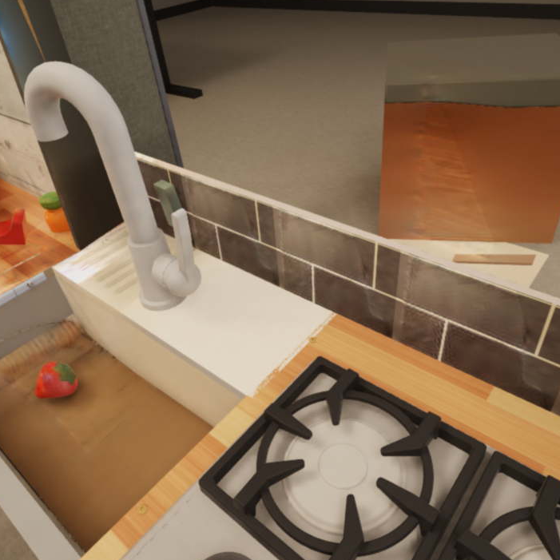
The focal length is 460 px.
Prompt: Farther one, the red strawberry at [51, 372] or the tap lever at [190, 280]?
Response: red strawberry

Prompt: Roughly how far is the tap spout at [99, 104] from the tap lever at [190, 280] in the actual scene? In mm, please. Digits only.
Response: 158

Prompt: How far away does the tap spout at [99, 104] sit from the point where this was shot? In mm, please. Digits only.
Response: 352

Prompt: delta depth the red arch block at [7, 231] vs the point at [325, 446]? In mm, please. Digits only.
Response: 208

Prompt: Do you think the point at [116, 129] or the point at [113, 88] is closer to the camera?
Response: point at [116, 129]

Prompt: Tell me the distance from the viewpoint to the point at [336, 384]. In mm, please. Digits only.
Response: 331

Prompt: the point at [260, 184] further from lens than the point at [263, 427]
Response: yes

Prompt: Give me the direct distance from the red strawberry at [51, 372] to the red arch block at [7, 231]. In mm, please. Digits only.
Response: 164

